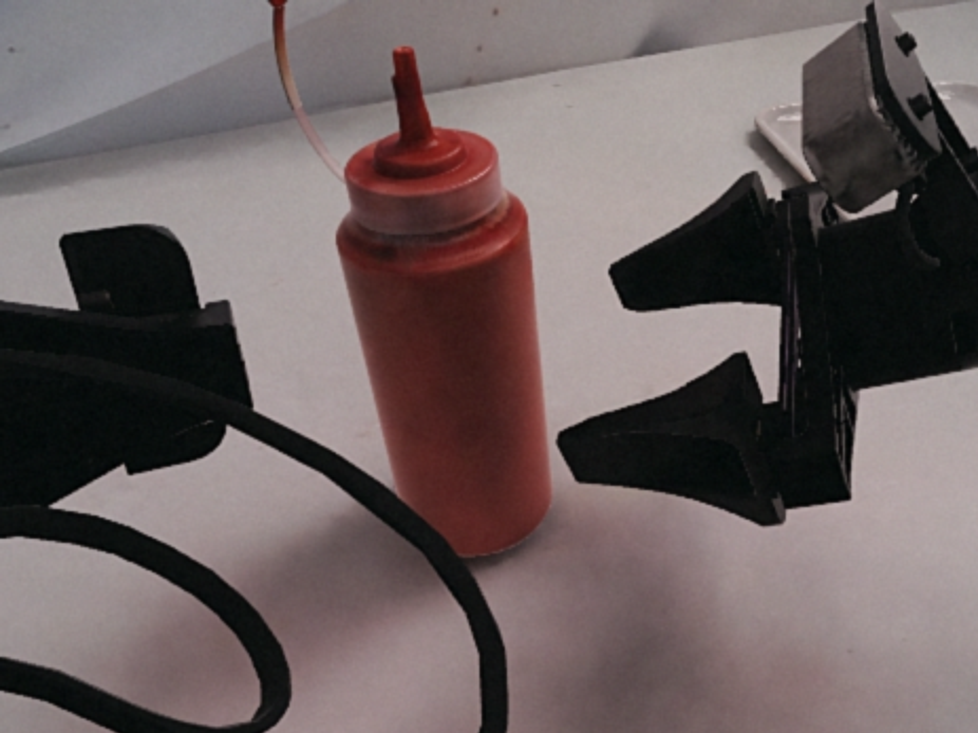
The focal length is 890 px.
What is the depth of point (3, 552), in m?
0.416
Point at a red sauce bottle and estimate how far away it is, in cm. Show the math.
Location: (469, 467)
Endpoints: (372, 390), (540, 364)
Apparent span = sqrt((540 - 372)**2 + (390 - 364)**2) = 170 px
Physical span ~ 6.6 cm
Depth = focal length * physical span / apparent span = 890 * 6.6 / 170 = 34.6 cm
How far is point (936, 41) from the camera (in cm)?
83.3
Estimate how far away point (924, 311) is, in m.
0.272
